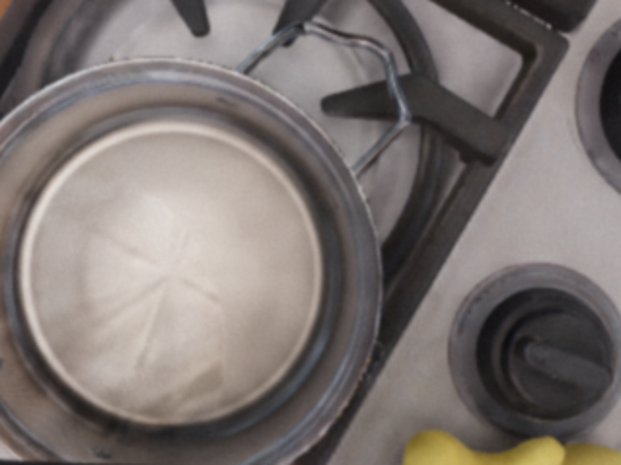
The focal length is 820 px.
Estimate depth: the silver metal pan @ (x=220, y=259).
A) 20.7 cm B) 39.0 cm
A
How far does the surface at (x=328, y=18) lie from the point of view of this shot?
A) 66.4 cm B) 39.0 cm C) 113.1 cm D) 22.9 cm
D
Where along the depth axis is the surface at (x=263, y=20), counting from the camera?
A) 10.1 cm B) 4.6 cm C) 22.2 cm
C
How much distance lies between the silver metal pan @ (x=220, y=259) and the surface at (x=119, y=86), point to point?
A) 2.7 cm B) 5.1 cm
B
